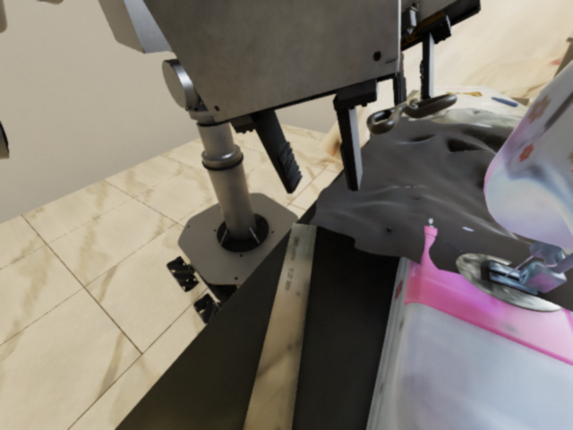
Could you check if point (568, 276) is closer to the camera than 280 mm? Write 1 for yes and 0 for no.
1
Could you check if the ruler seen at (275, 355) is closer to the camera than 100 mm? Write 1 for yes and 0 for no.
0
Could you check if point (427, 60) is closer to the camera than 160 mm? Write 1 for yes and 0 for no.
0
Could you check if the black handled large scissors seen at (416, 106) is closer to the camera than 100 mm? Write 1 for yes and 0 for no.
0
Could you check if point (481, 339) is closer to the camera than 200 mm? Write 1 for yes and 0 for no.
1
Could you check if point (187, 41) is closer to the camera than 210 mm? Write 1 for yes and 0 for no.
1
